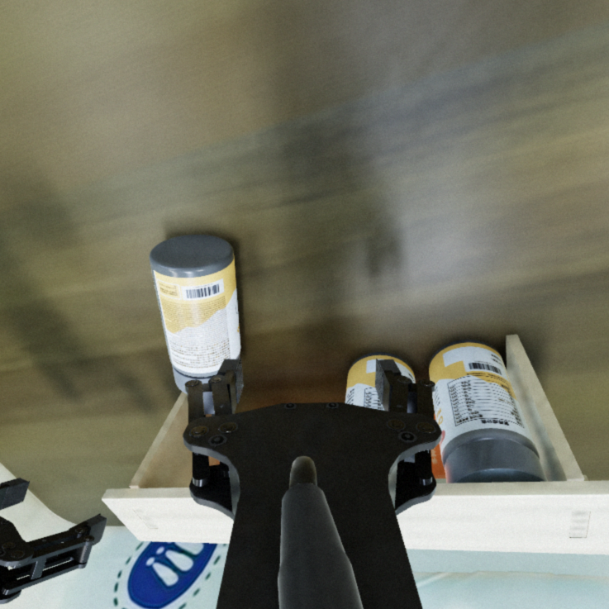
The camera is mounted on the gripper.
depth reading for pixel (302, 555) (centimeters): 4
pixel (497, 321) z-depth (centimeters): 28
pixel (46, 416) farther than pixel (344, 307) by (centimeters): 14
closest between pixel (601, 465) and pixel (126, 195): pixel (126, 195)
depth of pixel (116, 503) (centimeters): 26
